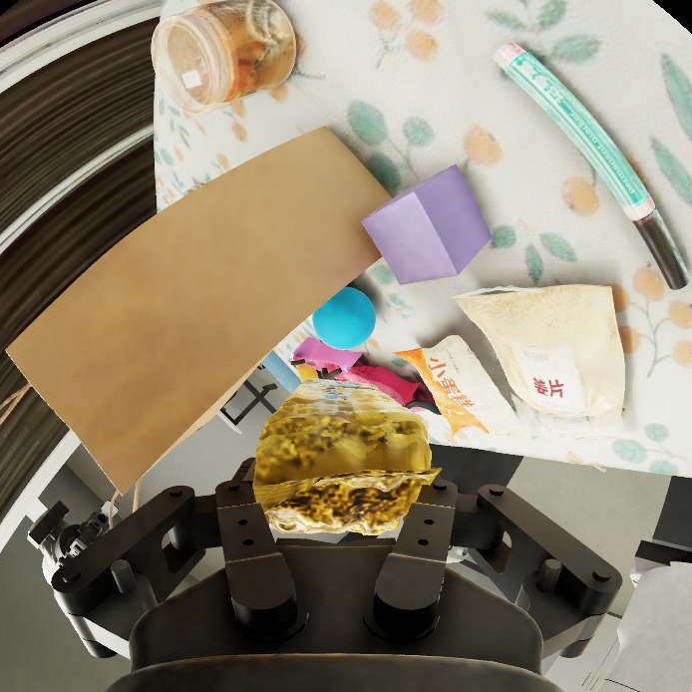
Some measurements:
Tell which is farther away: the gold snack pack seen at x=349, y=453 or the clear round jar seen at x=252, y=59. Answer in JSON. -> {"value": "clear round jar"}
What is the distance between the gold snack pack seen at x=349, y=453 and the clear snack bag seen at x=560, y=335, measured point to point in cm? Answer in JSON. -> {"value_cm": 15.1}
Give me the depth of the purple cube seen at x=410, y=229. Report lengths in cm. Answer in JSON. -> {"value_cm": 19.2}
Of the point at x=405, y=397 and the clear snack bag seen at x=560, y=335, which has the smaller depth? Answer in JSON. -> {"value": "clear snack bag seen at x=560, y=335"}
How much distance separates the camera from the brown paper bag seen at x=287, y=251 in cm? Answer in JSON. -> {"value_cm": 21.0}
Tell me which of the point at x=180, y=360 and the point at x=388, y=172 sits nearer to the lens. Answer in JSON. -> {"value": "point at x=180, y=360"}
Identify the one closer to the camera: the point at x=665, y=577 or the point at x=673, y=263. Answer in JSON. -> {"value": "point at x=673, y=263"}
